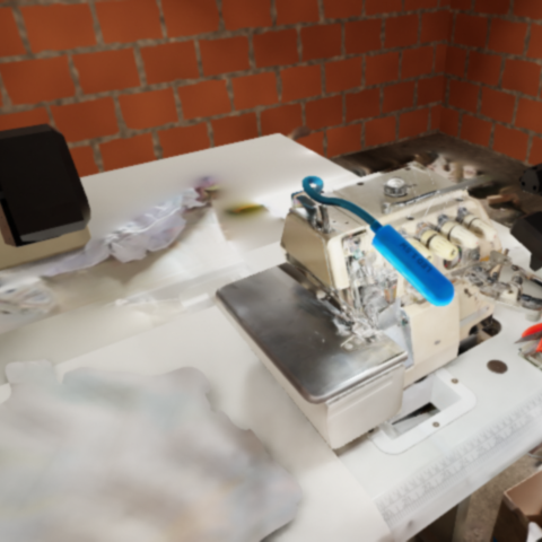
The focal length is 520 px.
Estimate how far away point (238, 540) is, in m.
0.443
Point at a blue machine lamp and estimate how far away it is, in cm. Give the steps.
Location: (426, 278)
Edges: (378, 230), (450, 302)
Size in the image = sqrt((450 - 378)^2 + (302 - 230)^2) = 102 px
True size ≈ 8.4 cm
Distance from the camera = focal length * true size / size in the image = 520 * 8.4 / 102 = 42.8 cm
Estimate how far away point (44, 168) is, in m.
0.289
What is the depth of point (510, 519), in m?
1.057
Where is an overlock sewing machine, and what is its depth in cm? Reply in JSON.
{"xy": [293, 325], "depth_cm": 54.2}
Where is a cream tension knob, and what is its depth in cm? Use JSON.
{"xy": [448, 254], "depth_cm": 50.1}
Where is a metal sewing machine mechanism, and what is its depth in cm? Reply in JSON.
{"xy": [509, 298], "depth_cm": 54.1}
